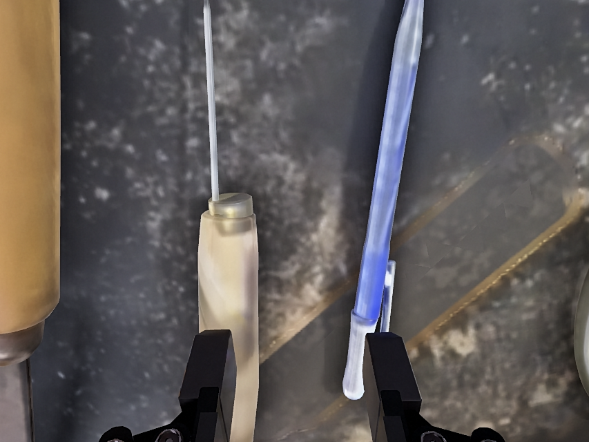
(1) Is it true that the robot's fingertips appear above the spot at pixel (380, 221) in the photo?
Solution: no
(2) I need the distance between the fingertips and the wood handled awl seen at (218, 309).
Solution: 1.5 in
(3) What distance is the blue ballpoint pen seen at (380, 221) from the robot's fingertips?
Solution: 2.0 in
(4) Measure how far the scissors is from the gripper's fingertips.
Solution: 4.4 in
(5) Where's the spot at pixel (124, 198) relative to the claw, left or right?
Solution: left
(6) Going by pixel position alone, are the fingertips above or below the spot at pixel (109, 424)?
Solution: above
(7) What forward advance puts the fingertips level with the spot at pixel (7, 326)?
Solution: 0.6 in
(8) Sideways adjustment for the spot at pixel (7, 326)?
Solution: 3.3 in left
